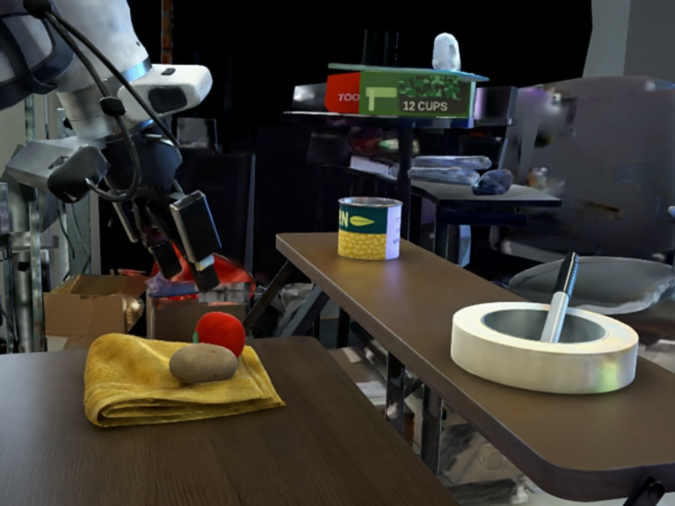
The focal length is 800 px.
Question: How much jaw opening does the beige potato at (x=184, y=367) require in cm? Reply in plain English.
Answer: 3.7cm, roughly.

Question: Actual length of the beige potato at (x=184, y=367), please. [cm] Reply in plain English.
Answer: close to 6.3cm

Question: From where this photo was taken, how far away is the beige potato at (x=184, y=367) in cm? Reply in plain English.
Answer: Its depth is about 73.8cm.

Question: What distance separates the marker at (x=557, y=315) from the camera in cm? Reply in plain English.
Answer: Looks like 51.2cm.

